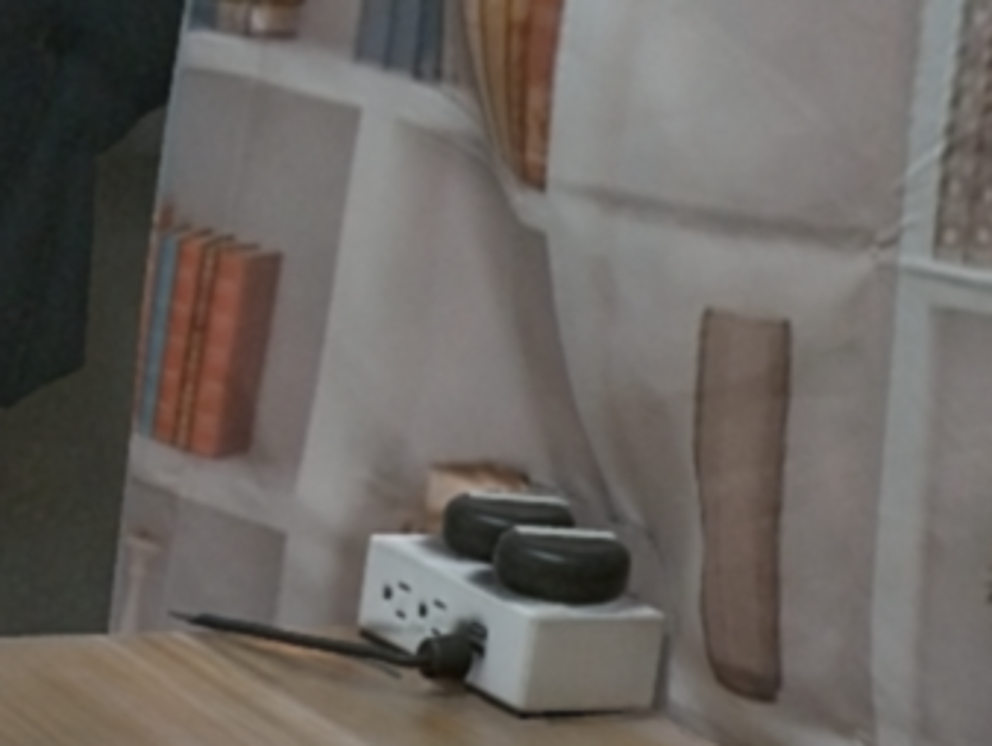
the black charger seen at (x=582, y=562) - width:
6 centimeters
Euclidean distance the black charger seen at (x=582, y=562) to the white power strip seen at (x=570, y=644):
4 centimeters
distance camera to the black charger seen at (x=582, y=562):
204 centimeters
